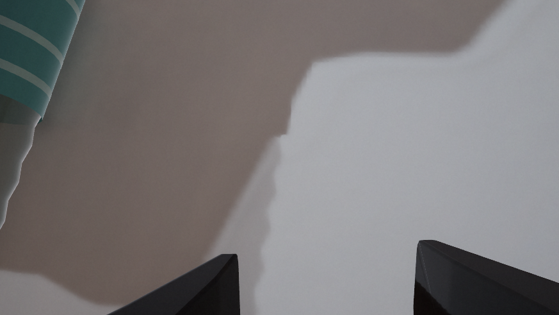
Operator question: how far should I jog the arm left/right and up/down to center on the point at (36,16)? 98 millimetres left, then 38 millimetres up
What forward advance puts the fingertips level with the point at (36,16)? 101 millimetres
